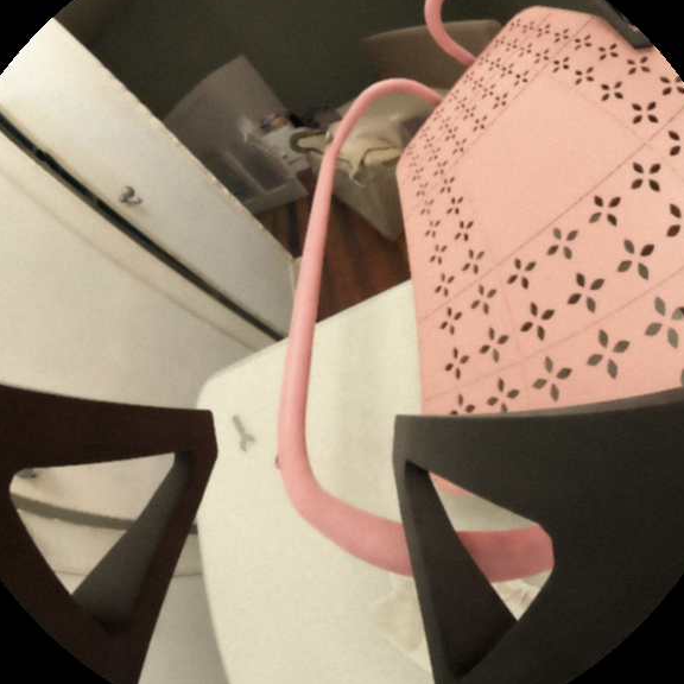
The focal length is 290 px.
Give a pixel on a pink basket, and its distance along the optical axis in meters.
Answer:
[525, 168], 0.138 meters

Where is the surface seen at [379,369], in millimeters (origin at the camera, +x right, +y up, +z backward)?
(37, -28, -289)

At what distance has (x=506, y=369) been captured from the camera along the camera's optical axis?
13.7 centimetres

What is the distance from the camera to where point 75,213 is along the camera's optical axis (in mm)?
359

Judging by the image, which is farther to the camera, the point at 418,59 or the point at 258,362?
the point at 418,59

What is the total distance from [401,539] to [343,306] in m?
1.22

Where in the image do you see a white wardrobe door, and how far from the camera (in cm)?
(217, 239), 78.8 cm

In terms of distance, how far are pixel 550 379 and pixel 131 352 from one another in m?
0.57

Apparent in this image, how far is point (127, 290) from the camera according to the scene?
0.46 m

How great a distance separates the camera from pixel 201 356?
1.949ft

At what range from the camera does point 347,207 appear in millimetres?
1590

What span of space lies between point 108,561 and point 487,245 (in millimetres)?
221

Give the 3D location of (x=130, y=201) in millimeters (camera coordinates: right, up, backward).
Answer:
(-477, 309, -477)

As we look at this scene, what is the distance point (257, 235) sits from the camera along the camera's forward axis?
3.521 feet

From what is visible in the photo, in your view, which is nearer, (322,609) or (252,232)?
(322,609)

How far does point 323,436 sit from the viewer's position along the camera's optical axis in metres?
0.29

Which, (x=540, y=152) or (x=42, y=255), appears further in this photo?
(x=42, y=255)

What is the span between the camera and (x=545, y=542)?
0.180 feet

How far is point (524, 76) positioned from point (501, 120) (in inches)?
2.05
